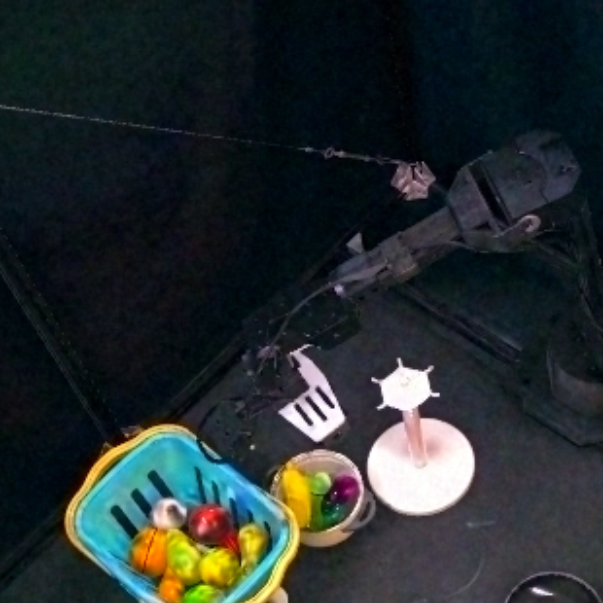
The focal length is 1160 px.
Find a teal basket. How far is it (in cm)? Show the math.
Location: (168, 446)
Opposite edges: (128, 591), (236, 470)
Span in pixels = √((236 − 128)² + (591 − 470)²) = 162 px
True span ≈ 18.7 cm
Distance = focal length × true span / span in pixels = 1160 × 18.7 / 162 = 133.9 cm
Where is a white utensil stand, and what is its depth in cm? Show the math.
Location: (411, 467)
Opposite edges: (379, 436), (464, 436)
Span in pixels = 464 − 379 = 85 px
True span ≈ 11.2 cm
Distance = focal length × true span / span in pixels = 1160 × 11.2 / 85 = 152.8 cm
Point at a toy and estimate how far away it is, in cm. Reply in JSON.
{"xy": [177, 551], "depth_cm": 142.0}
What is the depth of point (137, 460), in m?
1.421
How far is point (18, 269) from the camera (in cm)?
122.0
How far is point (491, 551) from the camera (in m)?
1.434
